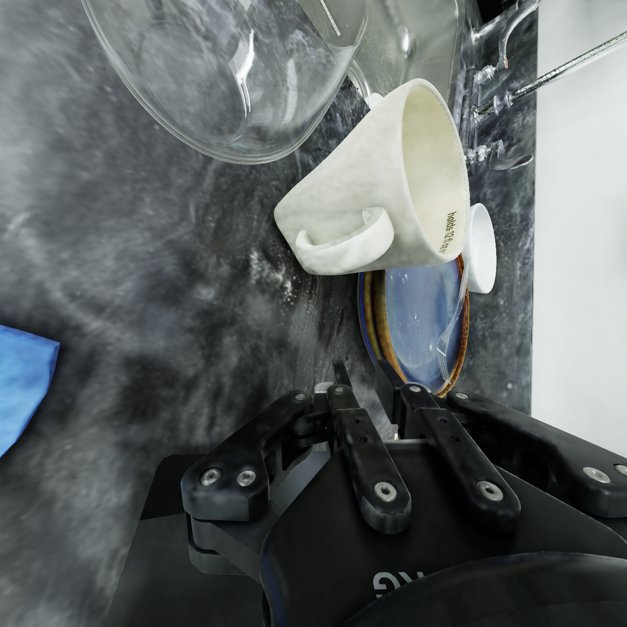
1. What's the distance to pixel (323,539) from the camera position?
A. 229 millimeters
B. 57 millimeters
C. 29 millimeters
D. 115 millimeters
B
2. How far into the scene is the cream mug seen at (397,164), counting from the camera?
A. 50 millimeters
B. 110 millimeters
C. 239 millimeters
B
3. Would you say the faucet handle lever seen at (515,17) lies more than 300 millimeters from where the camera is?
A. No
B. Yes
B
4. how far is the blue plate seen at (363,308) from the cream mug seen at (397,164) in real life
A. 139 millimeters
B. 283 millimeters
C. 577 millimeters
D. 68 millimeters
A
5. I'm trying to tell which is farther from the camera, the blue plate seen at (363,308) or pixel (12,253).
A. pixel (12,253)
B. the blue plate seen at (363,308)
B
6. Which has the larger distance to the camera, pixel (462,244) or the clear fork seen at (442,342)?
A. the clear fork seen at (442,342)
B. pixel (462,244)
A
